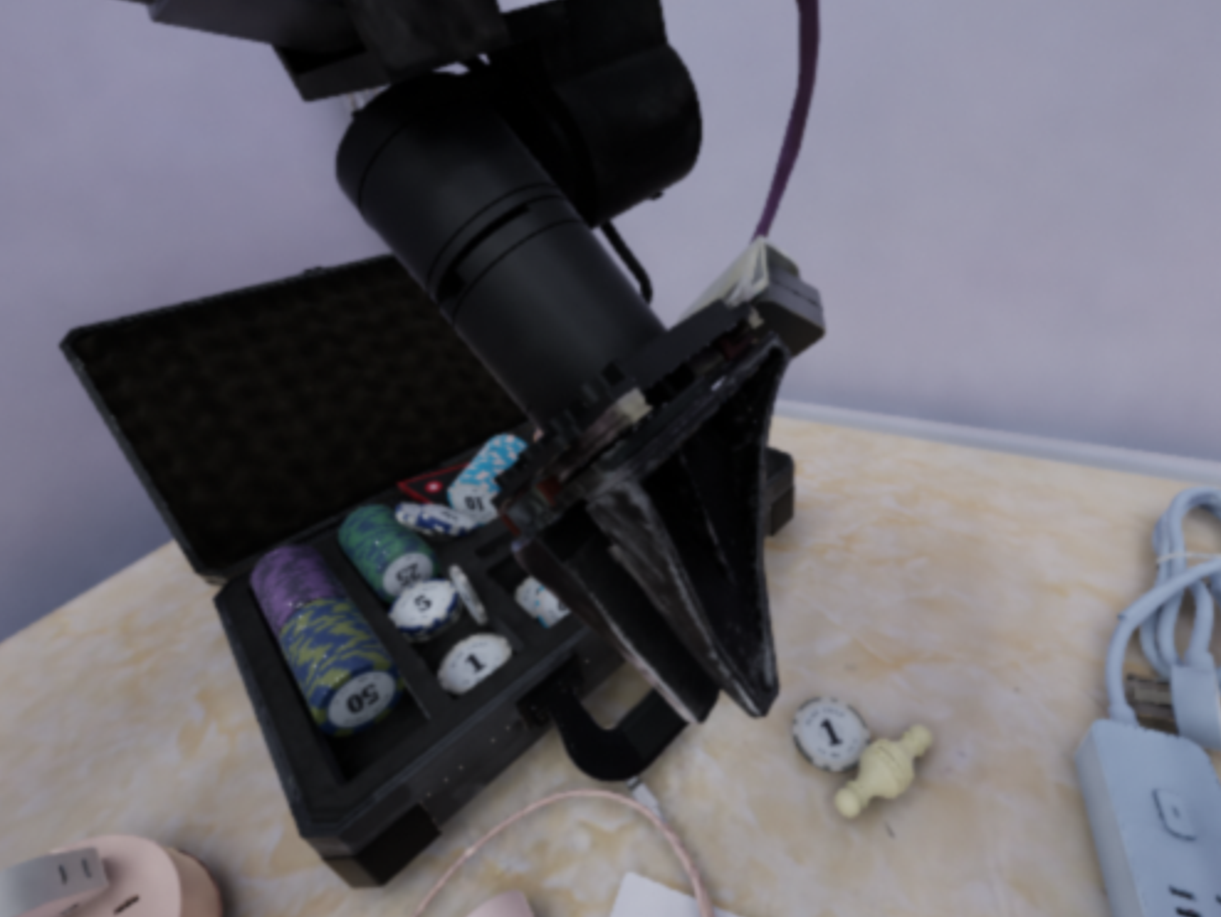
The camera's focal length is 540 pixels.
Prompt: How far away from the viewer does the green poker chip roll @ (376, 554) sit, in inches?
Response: about 13.0 inches

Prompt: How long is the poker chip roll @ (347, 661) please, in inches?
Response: about 3.0 inches

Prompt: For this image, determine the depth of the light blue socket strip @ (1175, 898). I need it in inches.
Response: about 7.9 inches

